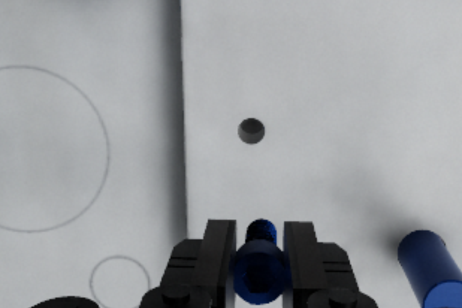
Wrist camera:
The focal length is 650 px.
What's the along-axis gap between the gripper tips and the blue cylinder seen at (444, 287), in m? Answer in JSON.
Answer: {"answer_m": 0.037}
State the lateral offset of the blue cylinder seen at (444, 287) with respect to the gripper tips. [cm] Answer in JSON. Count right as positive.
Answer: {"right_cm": 5.4}
